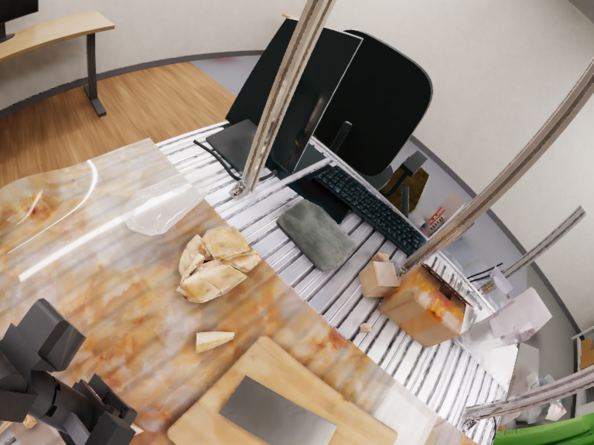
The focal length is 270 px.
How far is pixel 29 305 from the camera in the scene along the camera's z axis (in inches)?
11.61

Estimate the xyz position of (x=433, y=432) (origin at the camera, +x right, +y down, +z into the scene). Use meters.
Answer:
(0.292, 0.449, 0.405)

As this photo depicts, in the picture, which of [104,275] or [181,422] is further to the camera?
[104,275]

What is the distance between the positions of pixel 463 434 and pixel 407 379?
23.2cm

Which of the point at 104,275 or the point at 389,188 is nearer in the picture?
the point at 104,275

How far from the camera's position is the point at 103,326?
0.34 meters

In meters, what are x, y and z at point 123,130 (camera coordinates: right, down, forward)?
(-1.246, -0.658, 1.593)

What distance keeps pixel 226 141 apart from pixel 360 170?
26.72 inches

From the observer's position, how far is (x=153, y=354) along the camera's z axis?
355mm

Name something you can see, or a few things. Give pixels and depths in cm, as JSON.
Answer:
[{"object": "cardboard box", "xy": [428, 309], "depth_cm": 46.9}, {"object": "wooden cutting board", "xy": [361, 429], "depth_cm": 37.0}, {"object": "keyboard", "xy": [405, 242], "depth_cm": 69.1}, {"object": "clear plastic bag", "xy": [145, 219], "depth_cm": 45.9}, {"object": "kitchen knife", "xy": [261, 409], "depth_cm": 34.6}, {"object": "light brown block", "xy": [376, 272], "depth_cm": 54.1}]

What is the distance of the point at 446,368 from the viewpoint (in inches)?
20.23

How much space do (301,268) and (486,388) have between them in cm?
61.3

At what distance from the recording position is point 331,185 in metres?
0.72

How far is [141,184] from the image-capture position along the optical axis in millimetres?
536

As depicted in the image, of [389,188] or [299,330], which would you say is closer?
[299,330]

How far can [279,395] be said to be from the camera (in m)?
0.37

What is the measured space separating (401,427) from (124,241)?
0.65m

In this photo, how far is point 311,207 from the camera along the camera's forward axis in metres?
0.65
